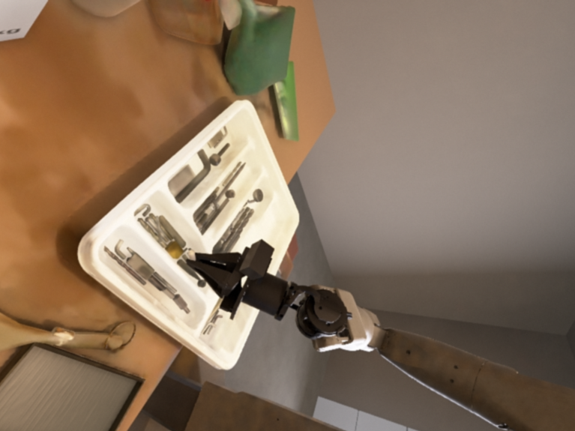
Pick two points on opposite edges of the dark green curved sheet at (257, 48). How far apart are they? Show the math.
Real size ≈ 12.9 cm
Endpoints: (227, 45), (289, 53)
Apparent size = √((289 - 227)² + (53 - 45)²) = 63 px
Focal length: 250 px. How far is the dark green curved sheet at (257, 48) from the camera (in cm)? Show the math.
Depth = focal length × real size / apparent size = 250 × 12.9 / 63 = 51.2 cm
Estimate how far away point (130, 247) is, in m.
0.345
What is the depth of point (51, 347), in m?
0.266
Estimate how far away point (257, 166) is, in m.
0.569
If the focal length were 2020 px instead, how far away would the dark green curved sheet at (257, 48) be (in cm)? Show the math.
Depth = focal length × real size / apparent size = 2020 × 12.9 / 63 = 413.6 cm
